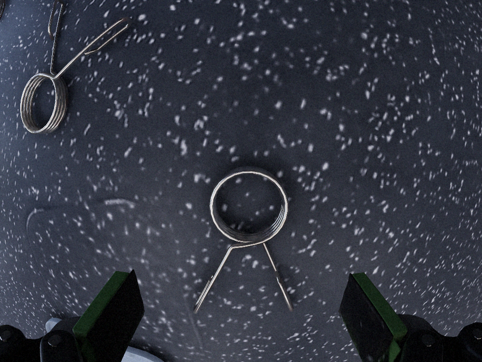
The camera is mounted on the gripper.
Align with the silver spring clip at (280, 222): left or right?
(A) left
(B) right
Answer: B
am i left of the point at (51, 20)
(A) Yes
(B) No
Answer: B
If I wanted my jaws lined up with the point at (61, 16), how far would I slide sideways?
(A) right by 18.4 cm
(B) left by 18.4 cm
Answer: B
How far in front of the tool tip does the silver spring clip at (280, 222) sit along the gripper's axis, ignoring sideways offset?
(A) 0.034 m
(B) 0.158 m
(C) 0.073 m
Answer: C
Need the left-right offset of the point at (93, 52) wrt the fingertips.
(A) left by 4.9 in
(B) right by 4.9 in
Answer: A
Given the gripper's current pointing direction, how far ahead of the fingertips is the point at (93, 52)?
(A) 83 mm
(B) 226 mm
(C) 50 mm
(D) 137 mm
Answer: A
